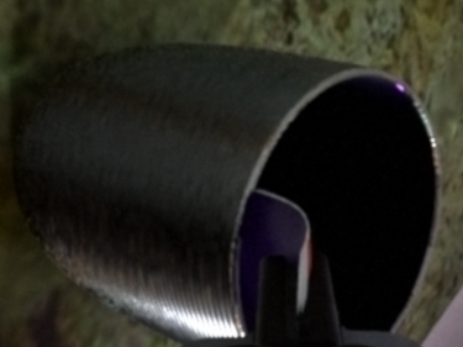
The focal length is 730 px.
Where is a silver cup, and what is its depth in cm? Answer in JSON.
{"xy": [146, 179], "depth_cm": 16.3}
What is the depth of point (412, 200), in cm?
20.5
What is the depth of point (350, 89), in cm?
19.6
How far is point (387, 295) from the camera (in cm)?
20.4
